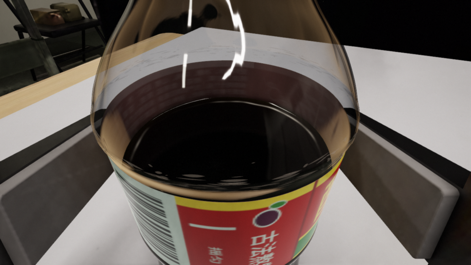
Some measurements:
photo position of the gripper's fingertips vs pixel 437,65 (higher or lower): Lower
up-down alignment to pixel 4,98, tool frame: Down 4.0 centimeters
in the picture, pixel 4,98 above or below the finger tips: Above
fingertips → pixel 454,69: 40.8 centimeters
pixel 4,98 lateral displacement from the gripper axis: Left 28.4 centimeters
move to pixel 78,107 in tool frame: Left 15.6 centimeters, then down 3.5 centimeters, then forward 15.5 centimeters
